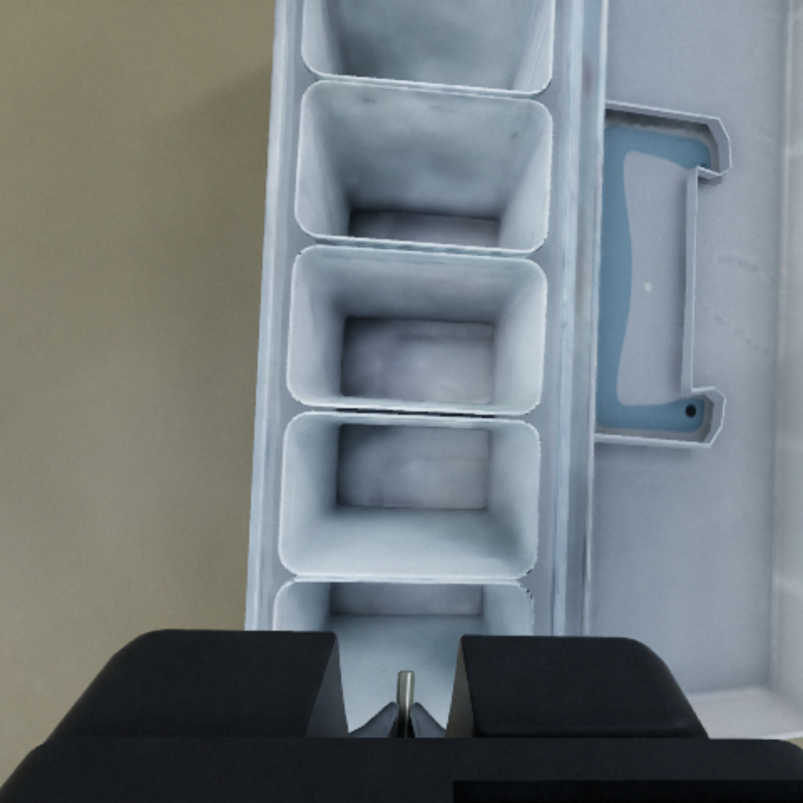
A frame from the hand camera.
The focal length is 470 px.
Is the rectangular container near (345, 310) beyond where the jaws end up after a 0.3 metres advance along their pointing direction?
No.

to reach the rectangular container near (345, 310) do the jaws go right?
No.

